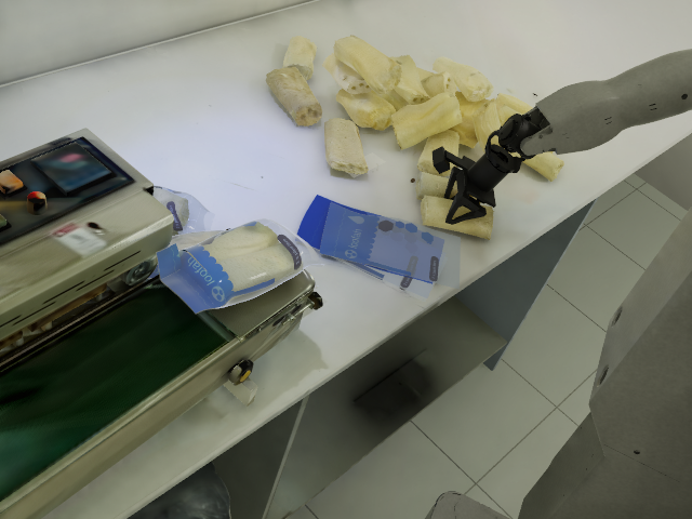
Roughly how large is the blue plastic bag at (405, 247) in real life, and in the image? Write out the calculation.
True span ≈ 26.0 cm
Opposite edges: (324, 227), (460, 261)
Apparent span = √((460 − 324)² + (261 − 227)²) = 140 px
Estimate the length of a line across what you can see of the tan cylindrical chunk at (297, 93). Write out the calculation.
True span ≈ 7.0 cm
Opposite edges: (282, 104), (309, 85)
Apparent span = √((309 − 282)² + (104 − 85)²) = 33 px
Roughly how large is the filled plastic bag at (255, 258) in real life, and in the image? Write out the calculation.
True span ≈ 20.6 cm
Opposite edges: (165, 284), (308, 244)
Apparent span = √((308 − 165)² + (284 − 244)²) = 148 px
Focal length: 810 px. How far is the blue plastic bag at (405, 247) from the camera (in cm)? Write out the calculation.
Depth = focal length × true span / apparent span = 810 × 26.0 / 140 = 150.4 cm
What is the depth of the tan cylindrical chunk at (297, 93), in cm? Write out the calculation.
Depth = focal length × true span / apparent span = 810 × 7.0 / 33 = 171.8 cm
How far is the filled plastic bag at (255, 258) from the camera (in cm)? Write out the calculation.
Depth = focal length × true span / apparent span = 810 × 20.6 / 148 = 112.7 cm
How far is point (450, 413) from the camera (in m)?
2.29
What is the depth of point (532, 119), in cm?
146.0
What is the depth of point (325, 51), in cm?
192.3
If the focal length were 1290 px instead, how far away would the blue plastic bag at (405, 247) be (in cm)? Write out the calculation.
Depth = focal length × true span / apparent span = 1290 × 26.0 / 140 = 239.6 cm
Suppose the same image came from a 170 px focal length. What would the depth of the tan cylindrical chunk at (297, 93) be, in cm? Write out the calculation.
Depth = focal length × true span / apparent span = 170 × 7.0 / 33 = 36.1 cm
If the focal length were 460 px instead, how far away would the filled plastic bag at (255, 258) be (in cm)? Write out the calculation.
Depth = focal length × true span / apparent span = 460 × 20.6 / 148 = 64.0 cm
